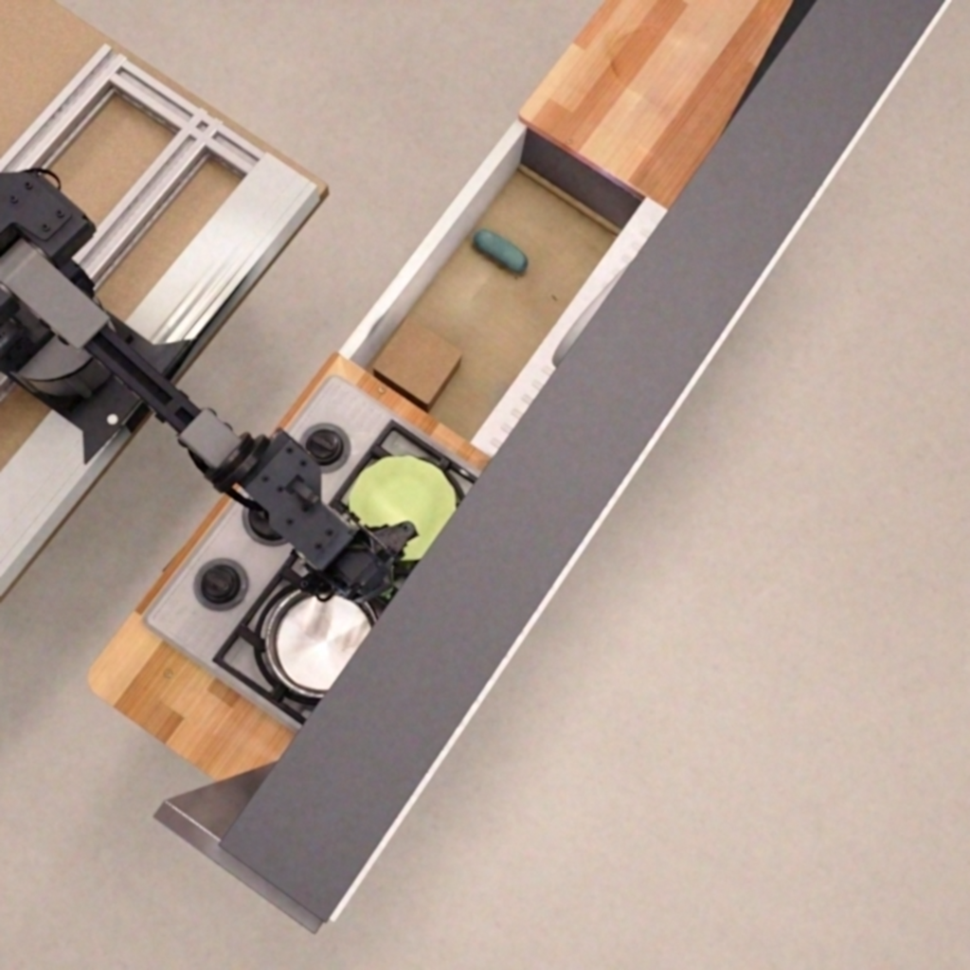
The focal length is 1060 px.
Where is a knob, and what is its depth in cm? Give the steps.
Location: (227, 582)
Edge pixels: (200, 584), (240, 584)
Span in pixels = 240 - 200 = 40 px
True span ≈ 3.6 cm
Distance from the camera = focal length * true span / span in pixels = 1060 * 3.6 / 40 = 95.4 cm
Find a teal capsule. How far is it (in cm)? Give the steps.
Location: (512, 261)
Edge pixels: (475, 232), (527, 267)
Span in pixels = sqrt((527 - 475)^2 + (267 - 232)^2) = 63 px
True span ≈ 6.9 cm
Distance from the camera = focal length * true span / span in pixels = 1060 * 6.9 / 63 = 116.1 cm
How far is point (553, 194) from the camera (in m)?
1.184
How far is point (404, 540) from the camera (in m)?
0.828
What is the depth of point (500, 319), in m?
1.149
